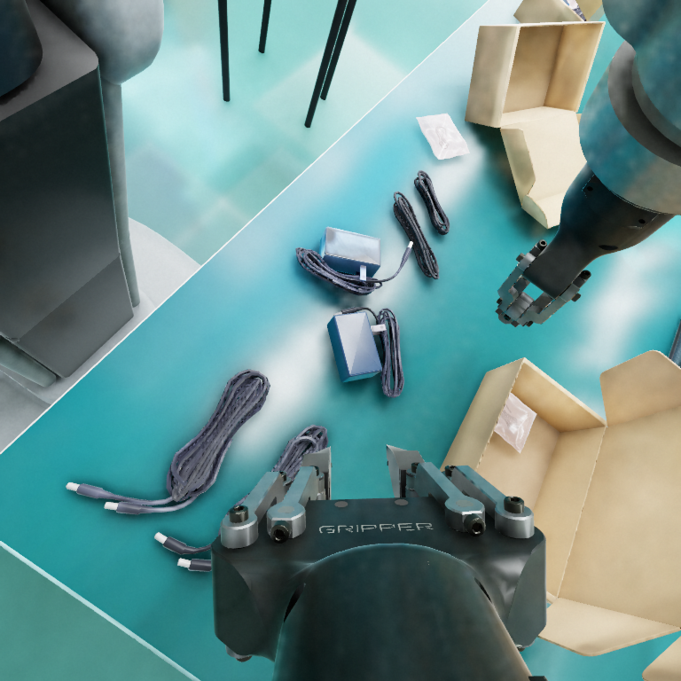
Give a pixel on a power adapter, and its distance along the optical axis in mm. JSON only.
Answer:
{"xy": [333, 252], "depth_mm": 373}

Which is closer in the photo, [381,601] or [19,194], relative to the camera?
[381,601]

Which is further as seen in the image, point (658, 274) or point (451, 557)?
point (658, 274)

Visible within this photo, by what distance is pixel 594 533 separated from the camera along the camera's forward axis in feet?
0.990

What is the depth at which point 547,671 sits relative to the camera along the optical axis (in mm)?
333

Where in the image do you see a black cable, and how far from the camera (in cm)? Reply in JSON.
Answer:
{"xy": [408, 218], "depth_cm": 42.7}

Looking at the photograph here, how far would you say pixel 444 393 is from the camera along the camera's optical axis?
0.389 m

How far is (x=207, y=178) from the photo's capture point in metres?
1.238

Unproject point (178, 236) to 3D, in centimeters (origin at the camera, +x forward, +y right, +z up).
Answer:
(114.8, -46.6, 30.0)

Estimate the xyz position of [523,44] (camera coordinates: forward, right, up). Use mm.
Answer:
(516, 237, 383)

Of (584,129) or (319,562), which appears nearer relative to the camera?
(319,562)

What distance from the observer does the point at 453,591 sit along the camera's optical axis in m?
0.073

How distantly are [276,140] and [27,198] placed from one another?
48.94 inches

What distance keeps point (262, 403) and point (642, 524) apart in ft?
0.928

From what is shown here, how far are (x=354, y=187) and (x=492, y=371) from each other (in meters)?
0.245

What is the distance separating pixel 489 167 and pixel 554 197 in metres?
0.100

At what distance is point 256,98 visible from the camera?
140.0cm

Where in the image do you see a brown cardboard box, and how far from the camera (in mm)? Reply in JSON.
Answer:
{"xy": [530, 59], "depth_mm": 535}

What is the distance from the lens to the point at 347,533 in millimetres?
114

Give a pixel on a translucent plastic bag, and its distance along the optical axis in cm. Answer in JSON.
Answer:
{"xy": [437, 137], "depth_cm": 48.0}

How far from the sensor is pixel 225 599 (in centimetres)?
10.4
